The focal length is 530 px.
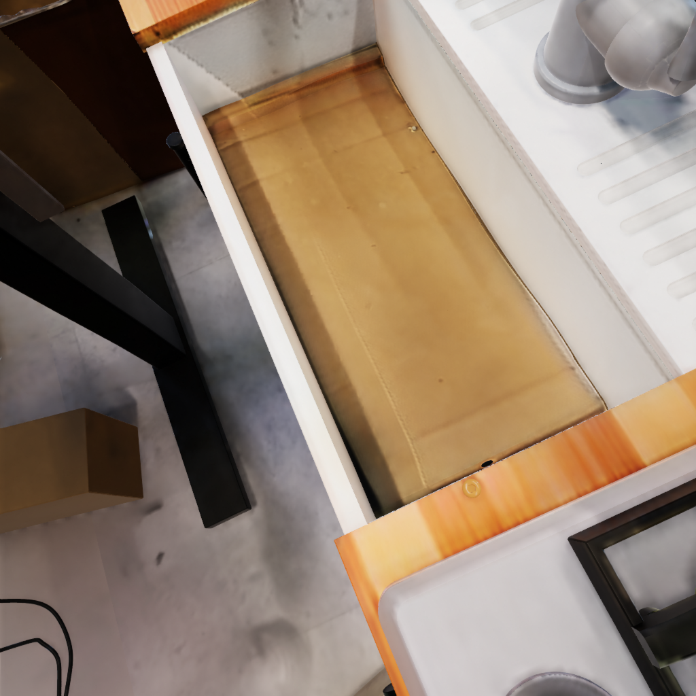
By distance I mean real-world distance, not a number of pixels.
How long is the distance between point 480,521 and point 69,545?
79.1 cm

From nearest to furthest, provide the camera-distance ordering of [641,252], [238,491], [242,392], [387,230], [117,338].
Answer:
[641,252], [387,230], [117,338], [238,491], [242,392]

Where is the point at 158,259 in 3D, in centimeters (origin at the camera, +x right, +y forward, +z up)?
(-32.9, 91.4, 15.3)

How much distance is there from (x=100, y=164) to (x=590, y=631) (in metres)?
0.994

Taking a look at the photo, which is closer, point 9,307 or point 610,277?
point 610,277

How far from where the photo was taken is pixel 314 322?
344 mm

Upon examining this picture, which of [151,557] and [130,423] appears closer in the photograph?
[151,557]

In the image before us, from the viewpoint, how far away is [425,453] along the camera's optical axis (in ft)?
1.008

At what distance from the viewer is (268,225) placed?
0.372 m

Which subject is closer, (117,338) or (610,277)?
(610,277)

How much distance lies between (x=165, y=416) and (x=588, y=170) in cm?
74.6

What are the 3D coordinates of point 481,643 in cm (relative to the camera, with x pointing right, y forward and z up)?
(4.8, 18.9, -10.6)

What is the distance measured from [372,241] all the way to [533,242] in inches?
4.26

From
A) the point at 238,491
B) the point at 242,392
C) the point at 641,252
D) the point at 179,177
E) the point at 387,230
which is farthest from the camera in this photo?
the point at 179,177

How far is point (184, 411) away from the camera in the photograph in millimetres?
813

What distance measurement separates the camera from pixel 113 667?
737mm

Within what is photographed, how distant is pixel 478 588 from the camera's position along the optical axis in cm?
19.5

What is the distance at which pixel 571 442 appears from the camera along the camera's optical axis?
0.718 feet

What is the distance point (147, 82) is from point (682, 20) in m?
0.768

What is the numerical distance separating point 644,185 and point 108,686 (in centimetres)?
86.7

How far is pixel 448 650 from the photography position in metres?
0.190

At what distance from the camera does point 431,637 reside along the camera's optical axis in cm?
19.2

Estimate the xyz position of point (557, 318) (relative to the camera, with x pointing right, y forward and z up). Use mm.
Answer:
(127, 319, 18)
